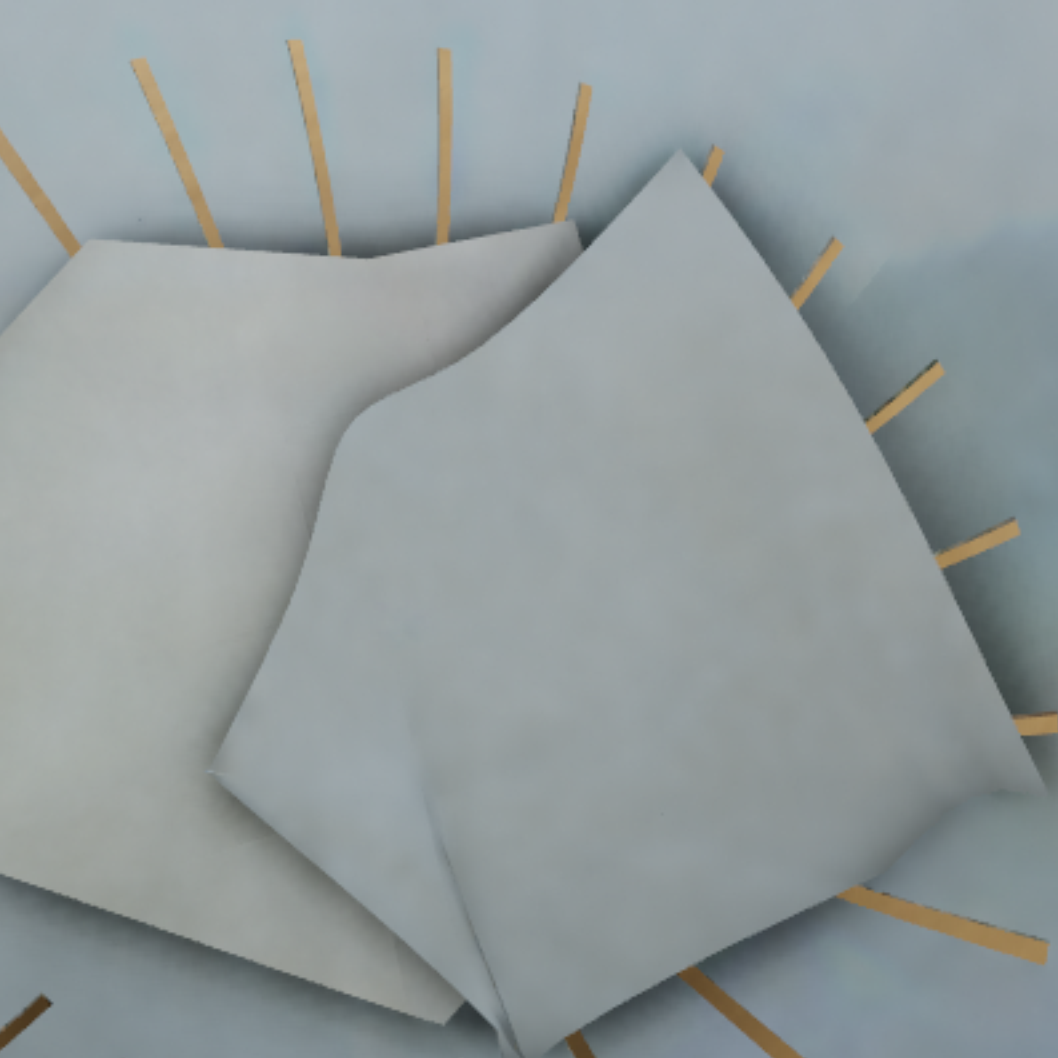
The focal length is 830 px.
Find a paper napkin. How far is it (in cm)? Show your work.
Pixel: (539, 563)
Endpoints: (249, 807), (884, 460)
Apparent size = √((884 − 249)² + (807 − 460)²) = 724 px
Actual size ≈ 12.4 cm
Depth = focal length × actual size ÷ apparent size = 830 × 12.4 ÷ 724 = 14.2 cm
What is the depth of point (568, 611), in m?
0.15
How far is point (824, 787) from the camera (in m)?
0.13
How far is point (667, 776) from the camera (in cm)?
14.0
